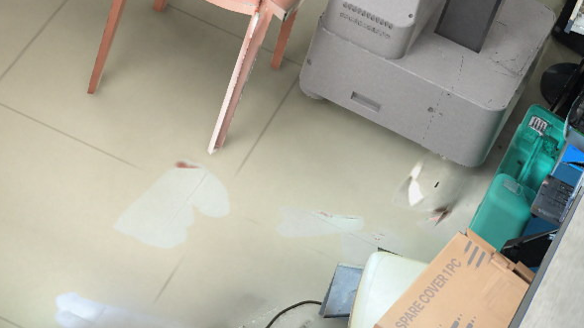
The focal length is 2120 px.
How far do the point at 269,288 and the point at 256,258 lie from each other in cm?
9.4

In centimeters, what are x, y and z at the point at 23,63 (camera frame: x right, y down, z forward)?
(-64.2, -23.9, 505.7)

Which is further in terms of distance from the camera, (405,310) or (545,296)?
(405,310)

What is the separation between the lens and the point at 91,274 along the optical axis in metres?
4.61

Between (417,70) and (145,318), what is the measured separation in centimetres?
95.8

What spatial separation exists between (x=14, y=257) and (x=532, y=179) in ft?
3.95

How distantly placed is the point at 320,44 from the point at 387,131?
302mm

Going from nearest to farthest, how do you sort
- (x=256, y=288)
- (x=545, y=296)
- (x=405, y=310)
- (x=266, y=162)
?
1. (x=545, y=296)
2. (x=405, y=310)
3. (x=256, y=288)
4. (x=266, y=162)

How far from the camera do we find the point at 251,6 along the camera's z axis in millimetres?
4750

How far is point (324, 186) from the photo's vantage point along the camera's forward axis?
5021 millimetres

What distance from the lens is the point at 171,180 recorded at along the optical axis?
489.6 cm

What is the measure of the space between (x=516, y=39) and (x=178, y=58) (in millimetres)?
835

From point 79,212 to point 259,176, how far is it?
47.3 centimetres

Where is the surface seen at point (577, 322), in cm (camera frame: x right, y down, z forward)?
(49.7, 27.6, 369.0)

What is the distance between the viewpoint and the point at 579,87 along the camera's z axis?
5334 millimetres

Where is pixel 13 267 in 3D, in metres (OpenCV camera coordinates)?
(-0.600, 0.222, 4.567)

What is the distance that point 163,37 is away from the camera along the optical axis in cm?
526.9

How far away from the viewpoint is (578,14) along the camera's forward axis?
4537mm

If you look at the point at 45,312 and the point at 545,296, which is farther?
the point at 45,312

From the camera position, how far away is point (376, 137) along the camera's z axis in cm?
520.4

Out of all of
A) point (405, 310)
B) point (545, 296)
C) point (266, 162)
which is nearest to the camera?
point (545, 296)

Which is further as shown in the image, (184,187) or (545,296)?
(184,187)

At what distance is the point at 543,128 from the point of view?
4959 millimetres
